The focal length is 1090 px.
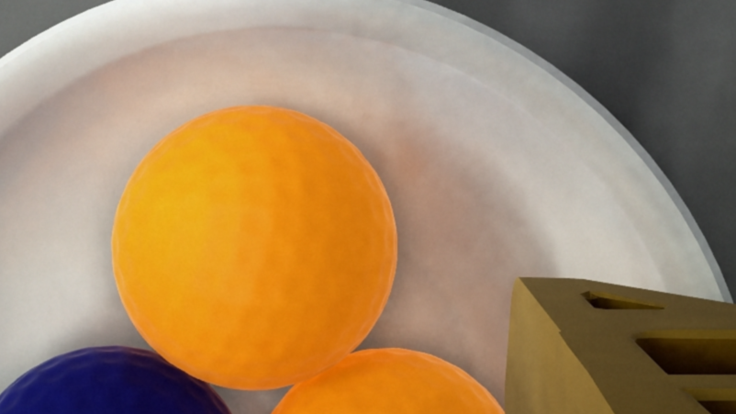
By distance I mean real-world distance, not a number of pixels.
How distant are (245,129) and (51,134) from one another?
0.088ft

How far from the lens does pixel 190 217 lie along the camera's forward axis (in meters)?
0.132

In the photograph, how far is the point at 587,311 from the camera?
0.073 meters

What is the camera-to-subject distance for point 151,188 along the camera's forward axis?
136 mm

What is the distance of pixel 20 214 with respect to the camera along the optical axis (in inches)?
5.98

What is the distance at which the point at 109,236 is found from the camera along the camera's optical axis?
0.166 metres

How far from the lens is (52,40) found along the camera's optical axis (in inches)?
4.94

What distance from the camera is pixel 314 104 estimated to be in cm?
15.7

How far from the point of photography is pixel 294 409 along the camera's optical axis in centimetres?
14.5

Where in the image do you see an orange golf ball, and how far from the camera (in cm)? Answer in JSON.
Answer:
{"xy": [258, 243], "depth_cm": 13.0}

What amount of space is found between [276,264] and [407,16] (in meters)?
0.033

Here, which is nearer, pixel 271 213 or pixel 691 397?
pixel 691 397

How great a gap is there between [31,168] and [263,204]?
0.037m

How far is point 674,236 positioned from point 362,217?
38 millimetres

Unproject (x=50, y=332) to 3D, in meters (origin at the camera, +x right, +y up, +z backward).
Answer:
(-0.048, -0.019, -0.165)

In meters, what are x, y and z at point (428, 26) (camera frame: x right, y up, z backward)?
(0.007, 0.020, -0.123)

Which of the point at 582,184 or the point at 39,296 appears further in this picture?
the point at 39,296

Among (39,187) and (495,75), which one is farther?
(39,187)
